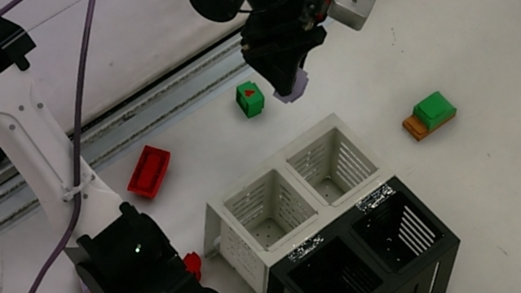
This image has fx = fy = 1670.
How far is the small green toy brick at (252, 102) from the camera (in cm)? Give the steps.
Actual span ≈ 4.4 cm
Edges: (240, 84), (260, 113)
Apparent span = √((260 − 240)² + (113 − 84)²) = 35 px
Distance from the camera = focal length × actual span / apparent span = 1670 × 4.4 / 35 = 209.9 cm
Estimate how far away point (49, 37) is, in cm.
208.3
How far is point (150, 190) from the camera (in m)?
1.99
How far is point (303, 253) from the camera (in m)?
1.82
